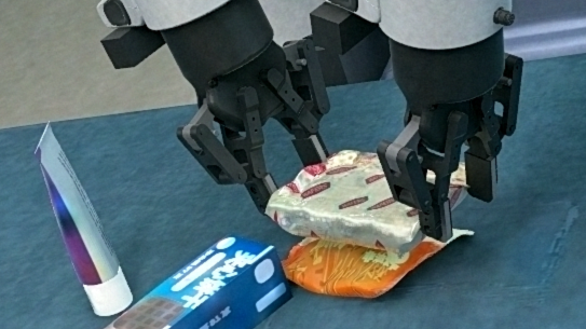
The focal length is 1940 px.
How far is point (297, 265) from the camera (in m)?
1.479
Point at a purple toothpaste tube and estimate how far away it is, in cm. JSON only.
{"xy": [70, 199], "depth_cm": 148.1}
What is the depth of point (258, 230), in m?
1.575
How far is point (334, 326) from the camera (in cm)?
141.6
